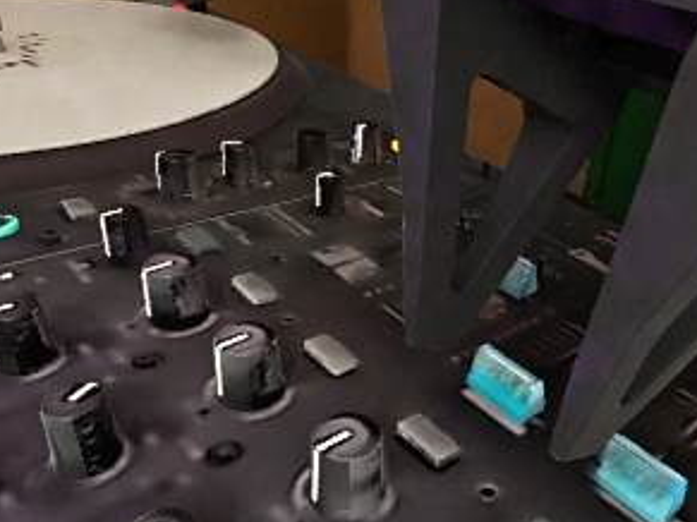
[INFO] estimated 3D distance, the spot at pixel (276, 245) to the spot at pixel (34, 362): 9 cm
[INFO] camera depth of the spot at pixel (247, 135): 35 cm
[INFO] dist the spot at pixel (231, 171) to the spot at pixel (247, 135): 7 cm
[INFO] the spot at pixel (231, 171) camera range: 29 cm
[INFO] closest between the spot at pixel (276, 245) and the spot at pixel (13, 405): the spot at pixel (13, 405)
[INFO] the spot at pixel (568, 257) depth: 24 cm
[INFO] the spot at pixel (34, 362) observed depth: 18 cm
